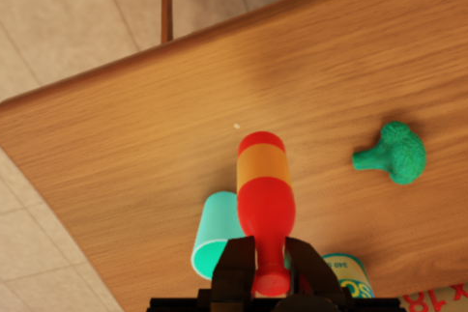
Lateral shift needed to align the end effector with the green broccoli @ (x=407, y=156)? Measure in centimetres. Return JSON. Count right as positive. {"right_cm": 11.4}
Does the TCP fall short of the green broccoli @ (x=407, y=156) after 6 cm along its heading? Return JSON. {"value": true}
